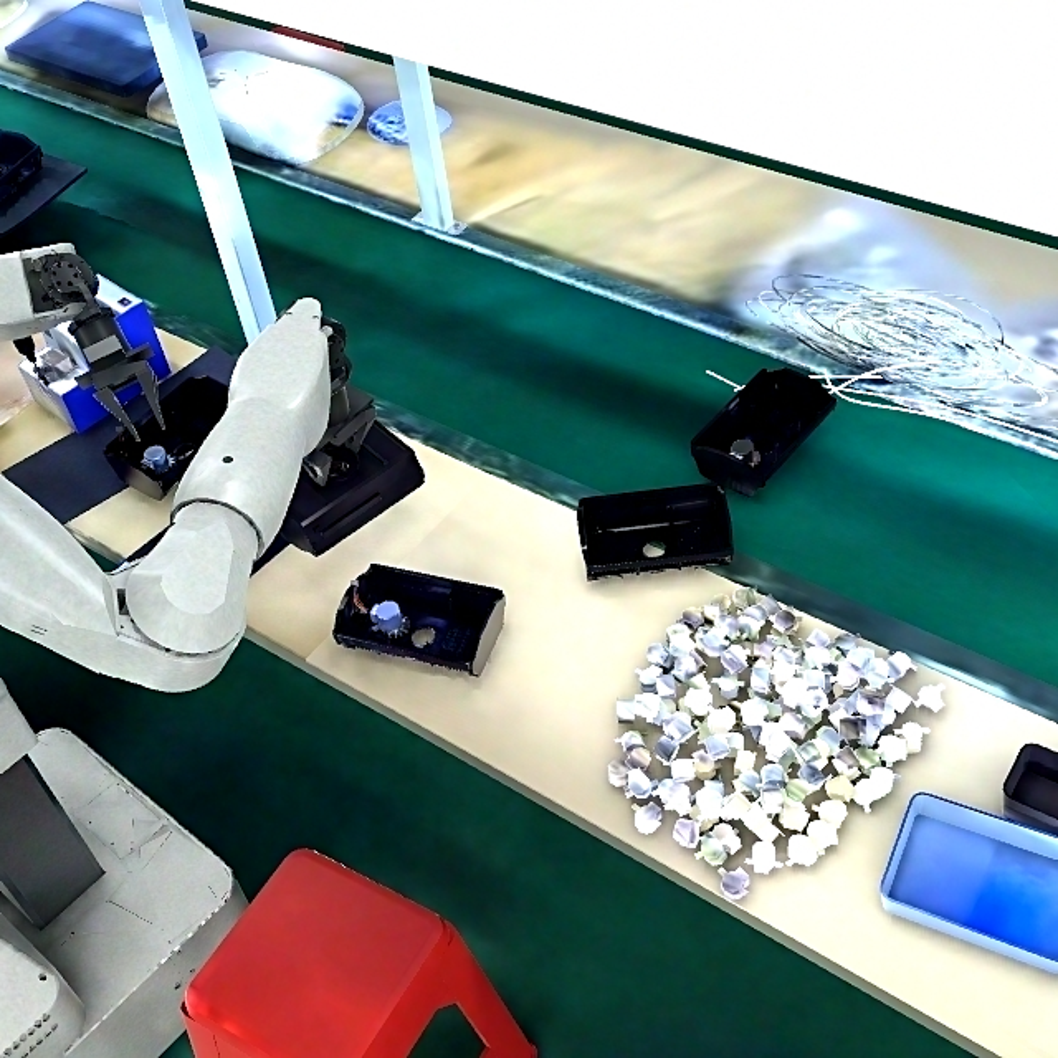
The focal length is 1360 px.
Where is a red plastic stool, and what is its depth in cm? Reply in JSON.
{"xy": [306, 944], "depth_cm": 172.8}
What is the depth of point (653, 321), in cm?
207.7
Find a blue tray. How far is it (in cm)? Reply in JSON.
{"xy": [986, 898], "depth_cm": 137.6}
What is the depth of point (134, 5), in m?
3.02
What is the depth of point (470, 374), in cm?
203.6
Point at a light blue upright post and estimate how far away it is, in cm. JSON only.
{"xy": [233, 242], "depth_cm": 190.4}
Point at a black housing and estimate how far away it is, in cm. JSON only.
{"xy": [701, 531], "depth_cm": 174.5}
